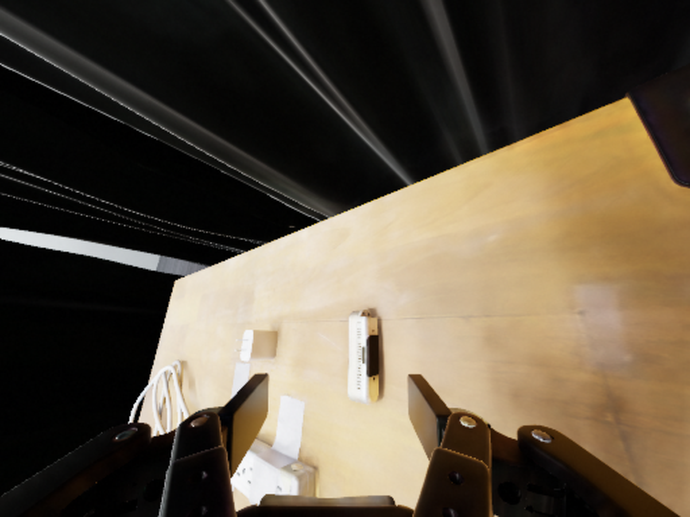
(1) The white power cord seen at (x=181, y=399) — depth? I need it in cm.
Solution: 45.2
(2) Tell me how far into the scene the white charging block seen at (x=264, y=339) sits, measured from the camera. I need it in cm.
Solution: 32.8
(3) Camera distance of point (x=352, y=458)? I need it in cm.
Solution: 22.4
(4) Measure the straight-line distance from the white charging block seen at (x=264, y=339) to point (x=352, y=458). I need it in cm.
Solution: 18.1
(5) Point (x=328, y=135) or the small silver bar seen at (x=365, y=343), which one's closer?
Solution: small silver bar seen at (x=365, y=343)
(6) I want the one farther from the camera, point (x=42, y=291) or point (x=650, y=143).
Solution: point (x=42, y=291)
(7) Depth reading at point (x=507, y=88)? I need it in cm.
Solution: 19.6
